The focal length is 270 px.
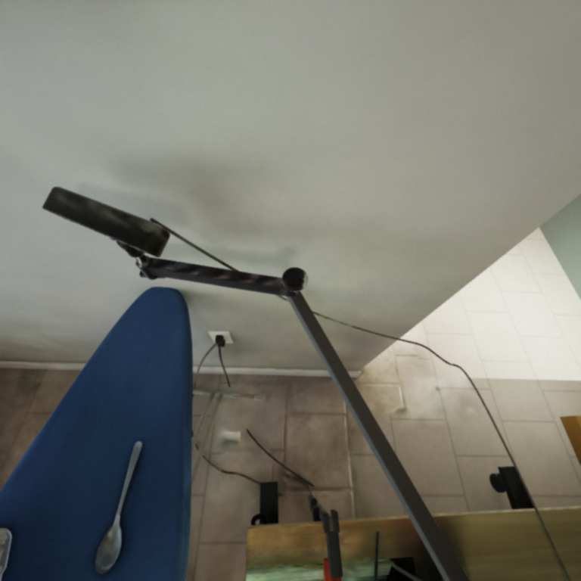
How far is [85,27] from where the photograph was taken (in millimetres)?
249

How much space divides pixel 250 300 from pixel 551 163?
0.61 m

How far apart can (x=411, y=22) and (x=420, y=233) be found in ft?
1.00

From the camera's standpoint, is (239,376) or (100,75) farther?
(239,376)

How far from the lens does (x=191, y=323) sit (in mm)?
872

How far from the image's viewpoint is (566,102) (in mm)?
299

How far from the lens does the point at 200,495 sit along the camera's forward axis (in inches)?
47.23

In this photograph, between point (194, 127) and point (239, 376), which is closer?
point (194, 127)

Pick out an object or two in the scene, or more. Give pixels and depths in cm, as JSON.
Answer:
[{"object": "silver spoon", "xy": [110, 544], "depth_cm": 44.1}]

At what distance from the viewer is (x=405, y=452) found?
1.33 metres

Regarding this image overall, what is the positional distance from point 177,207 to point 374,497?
1.45 meters

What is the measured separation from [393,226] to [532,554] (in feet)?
2.36

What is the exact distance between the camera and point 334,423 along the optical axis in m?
1.38

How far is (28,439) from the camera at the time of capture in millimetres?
1257

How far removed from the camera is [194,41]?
0.26 metres

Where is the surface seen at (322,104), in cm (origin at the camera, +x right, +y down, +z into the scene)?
(3.6, -20.7, 30.3)

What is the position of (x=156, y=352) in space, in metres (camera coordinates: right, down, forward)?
(-0.291, 0.134, 0.592)

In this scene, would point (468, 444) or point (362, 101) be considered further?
point (468, 444)
